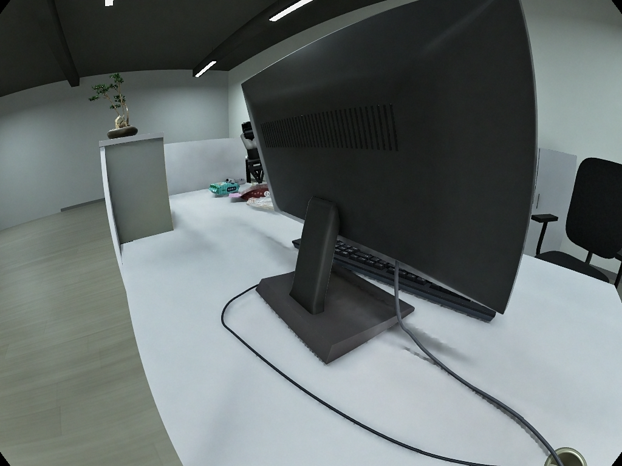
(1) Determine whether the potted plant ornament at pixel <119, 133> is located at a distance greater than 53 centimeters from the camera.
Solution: Yes
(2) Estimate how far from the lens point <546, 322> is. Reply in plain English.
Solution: 29.2 centimeters, roughly.
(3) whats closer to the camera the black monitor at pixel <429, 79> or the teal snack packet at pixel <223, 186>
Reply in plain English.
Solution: The black monitor sits closer.
